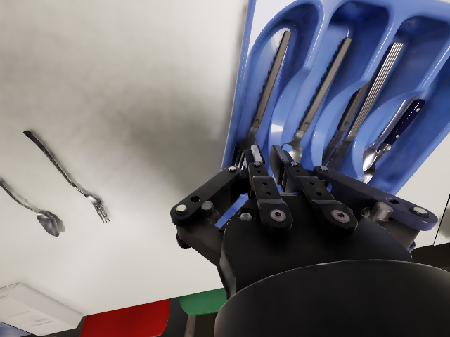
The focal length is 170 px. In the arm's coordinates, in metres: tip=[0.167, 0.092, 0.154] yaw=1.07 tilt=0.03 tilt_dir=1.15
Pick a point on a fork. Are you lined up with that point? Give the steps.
Fork: pixel (257, 119)
Where the gripper would land: (251, 126)
Gap right in the picture ≈ 0.007 m
Gap up in the picture ≈ 0.013 m
Picture right, in the arm's axes = (cos(yaw), sin(yaw)) = (cos(1.07), sin(1.07)) = (0.480, 0.877)
Picture up, in the arm's axes = (-sin(yaw), cos(yaw)) = (-0.877, 0.480)
Move = gap right × picture right + gap up × picture up = 0.007 × (0.480, 0.877) + 0.013 × (-0.877, 0.480) = (-0.008, 0.012) m
Goal = tip + move = (0.167, 0.092) + (-0.008, 0.012) = (0.159, 0.104) m
Distance to move = √((-0.008)² + 0.012²) = 0.014 m
Lined up (within 0.02 m)? 0.014 < 0.02, so yes
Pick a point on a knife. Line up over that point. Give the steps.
Knife: pixel (356, 122)
Where the gripper would land: (251, 126)
Gap right in the picture ≈ 0.153 m
Gap up in the picture ≈ 0.004 m
Picture right, in the arm's axes = (cos(yaw), sin(yaw)) = (cos(1.07), sin(1.07)) = (0.480, 0.877)
Picture up, in the arm's axes = (-sin(yaw), cos(yaw)) = (-0.877, 0.480)
Move = gap right × picture right + gap up × picture up = 0.153 × (0.480, 0.877) + 0.004 × (-0.877, 0.480) = (0.070, 0.136) m
Goal = tip + move = (0.167, 0.092) + (0.070, 0.136) = (0.237, 0.228) m
Distance to move = √(0.070² + 0.136²) = 0.153 m
Already lined up (within 0.02 m)? 0.153 ≥ 0.02, so no
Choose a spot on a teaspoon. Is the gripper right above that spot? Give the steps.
Teaspoon: pixel (413, 114)
Where the gripper would land: (251, 126)
Gap right in the picture ≈ 0.227 m
Gap up in the picture ≈ 0.015 m
Picture right, in the arm's axes = (cos(yaw), sin(yaw)) = (cos(1.07), sin(1.07)) = (0.480, 0.877)
Picture up, in the arm's axes = (-sin(yaw), cos(yaw)) = (-0.877, 0.480)
Move = gap right × picture right + gap up × picture up = 0.227 × (0.480, 0.877) + 0.015 × (-0.877, 0.480) = (0.096, 0.206) m
Goal = tip + move = (0.167, 0.092) + (0.096, 0.206) = (0.263, 0.298) m
Distance to move = √(0.096² + 0.206²) = 0.227 m
Lined up (within 0.02 m)? 0.227 ≥ 0.02, so no
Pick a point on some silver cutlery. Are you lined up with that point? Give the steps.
Silver cutlery: pixel (95, 199)
Where the gripper would land: (251, 126)
Gap right in the picture ≈ -0.295 m
Gap up in the picture ≈ -0.140 m
Picture right, in the arm's axes = (cos(yaw), sin(yaw)) = (cos(1.07), sin(1.07)) = (0.480, 0.877)
Picture up, in the arm's axes = (-sin(yaw), cos(yaw)) = (-0.877, 0.480)
Move = gap right × picture right + gap up × picture up = -0.295 × (0.480, 0.877) + (-0.140) × (-0.877, 0.480) = (-0.019, -0.326) m
Goal = tip + move = (0.167, 0.092) + (-0.019, -0.326) = (0.148, -0.234) m
Distance to move = √((-0.019)² + (-0.326)²) = 0.327 m
Lined up (within 0.02 m)? 0.327 ≥ 0.02, so no
